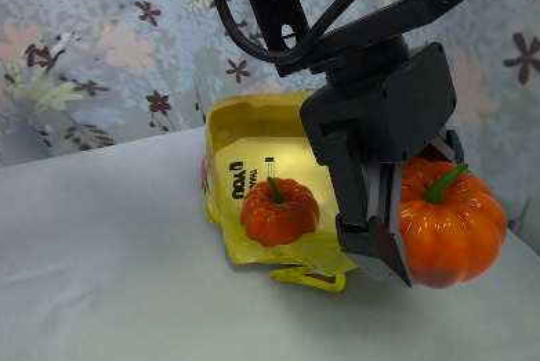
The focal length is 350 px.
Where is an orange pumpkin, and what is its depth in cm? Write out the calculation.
Location: (456, 230)
Opposite edges: (448, 287), (456, 166)
Size in pixels = sqrt((456 - 448)^2 + (287 - 166)^2) = 121 px
Real size ≈ 7.2 cm
Depth = focal length * real size / size in pixels = 350 * 7.2 / 121 = 20.8 cm
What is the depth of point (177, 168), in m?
0.52
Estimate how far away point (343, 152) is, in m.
0.18
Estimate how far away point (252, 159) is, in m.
0.51
